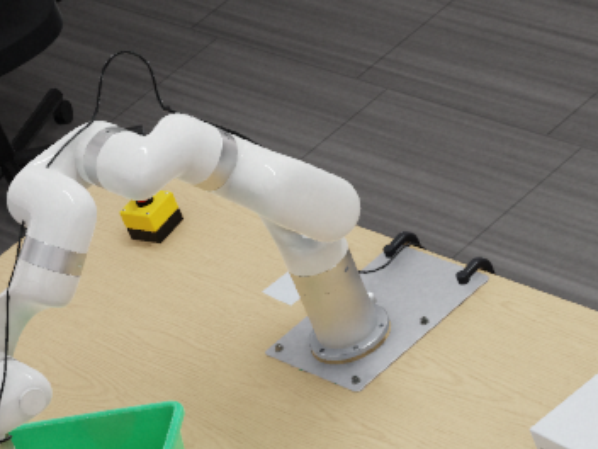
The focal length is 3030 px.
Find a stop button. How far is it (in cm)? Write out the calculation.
Position in the image: (136, 215)
Endpoints: (127, 228), (178, 207)
Size in pixels = sqrt((178 - 127)^2 + (228 - 207)^2) = 55 px
Physical size: about 9.0 cm
Depth = focal length * physical size / size in pixels = 3030 * 9.0 / 55 = 495.8 cm
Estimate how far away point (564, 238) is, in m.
5.87
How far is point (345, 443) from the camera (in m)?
4.35
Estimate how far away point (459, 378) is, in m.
4.38
